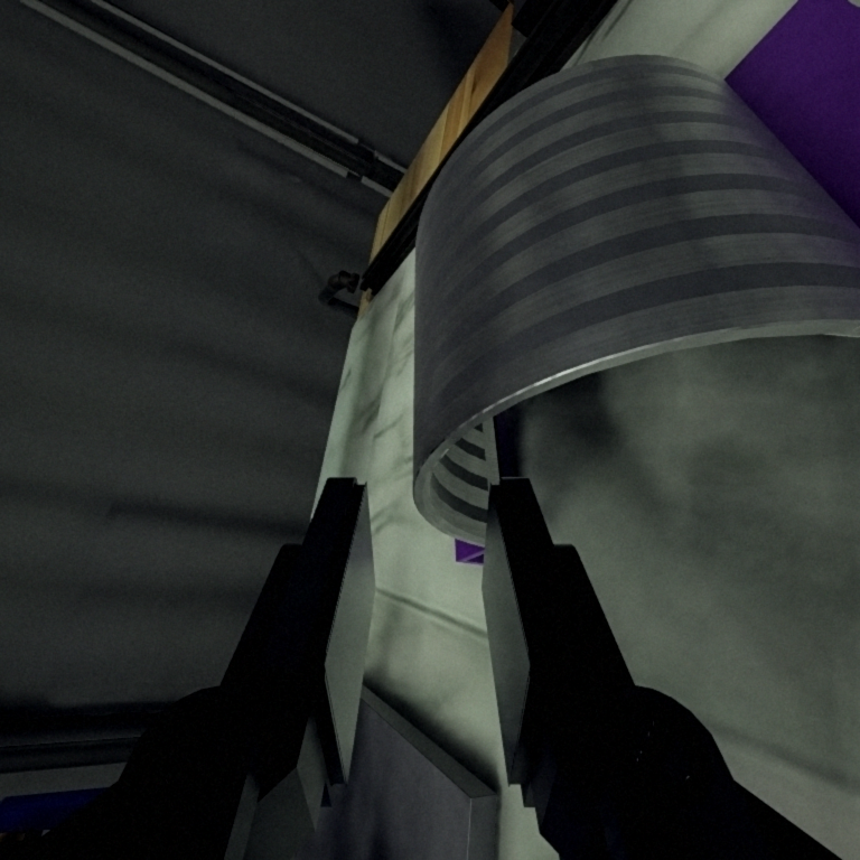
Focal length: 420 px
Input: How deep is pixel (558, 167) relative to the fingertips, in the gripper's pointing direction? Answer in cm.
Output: Pixel (558, 167) is 3 cm ahead.
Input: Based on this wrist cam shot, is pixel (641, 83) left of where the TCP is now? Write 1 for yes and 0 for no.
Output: 0
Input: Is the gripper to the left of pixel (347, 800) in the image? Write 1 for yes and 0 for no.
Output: 0
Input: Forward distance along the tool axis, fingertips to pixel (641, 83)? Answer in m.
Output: Roughly 0.05 m ahead of the tips.
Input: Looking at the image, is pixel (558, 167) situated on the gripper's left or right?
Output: Hmm, right.
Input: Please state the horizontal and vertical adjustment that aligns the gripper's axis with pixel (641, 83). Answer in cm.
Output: It's 5 cm right and 9 cm up.
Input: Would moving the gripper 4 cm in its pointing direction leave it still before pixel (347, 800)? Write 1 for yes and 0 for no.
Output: 0
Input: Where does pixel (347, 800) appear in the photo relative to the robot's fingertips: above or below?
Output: Pixel (347, 800) appears below the robot's fingertips in the photo.
